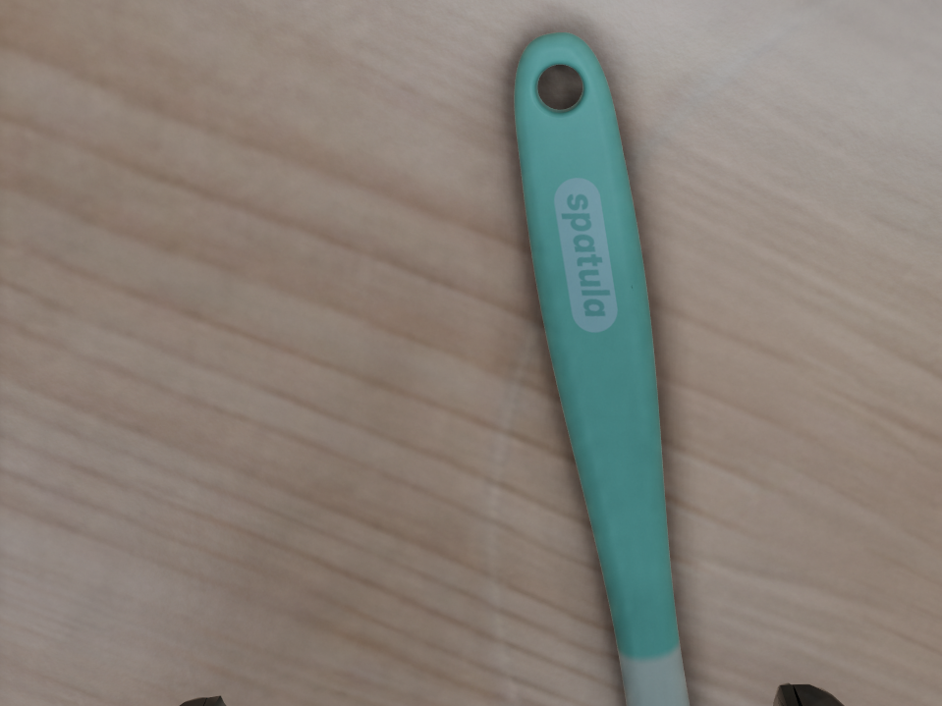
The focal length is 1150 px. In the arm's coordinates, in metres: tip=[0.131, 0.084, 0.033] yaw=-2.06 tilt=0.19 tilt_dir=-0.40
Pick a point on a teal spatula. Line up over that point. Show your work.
Teal spatula: at (600, 282)
Spot straight below the gripper: (501, 384)
Error right in the image ≈ 0.016 m
Error up in the image ≈ 0.020 m
Image right, in the arm's axes = (cos(yaw), sin(yaw)) = (cos(-2.06), sin(-2.06)) = (-0.470, -0.883)
Image up, in the arm's axes = (-sin(yaw), cos(yaw)) = (0.883, -0.470)
Move = error right * image right + error up * image up = 0.016 * (-0.470, -0.883) + 0.020 * (0.883, -0.470) = (0.010, -0.024) m
Target = tip + move = (0.131, 0.084) + (0.010, -0.024) = (0.141, 0.060) m
Length of the move = sqrt(0.010^2 + (-0.024)^2) = 0.026 m
Lined up already (within 0.02 m)? 0.026 >= 0.02, so no
